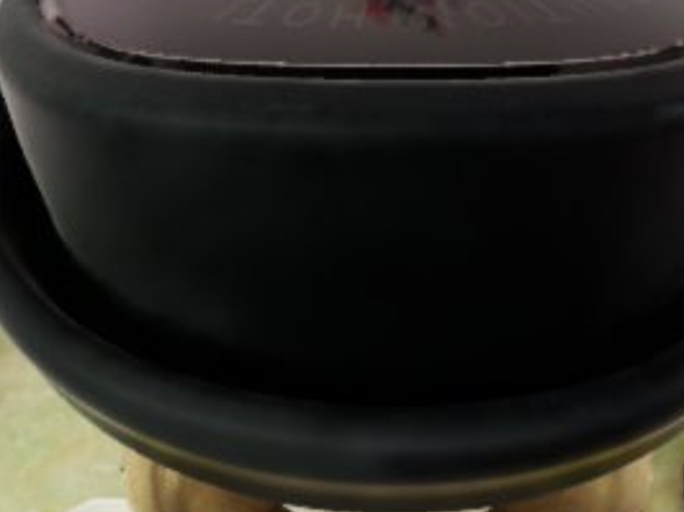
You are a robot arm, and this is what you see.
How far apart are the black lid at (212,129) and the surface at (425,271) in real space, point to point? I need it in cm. 1.2 centimeters
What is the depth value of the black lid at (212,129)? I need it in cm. 2.4 centimeters
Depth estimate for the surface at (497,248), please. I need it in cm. 2.7 centimeters
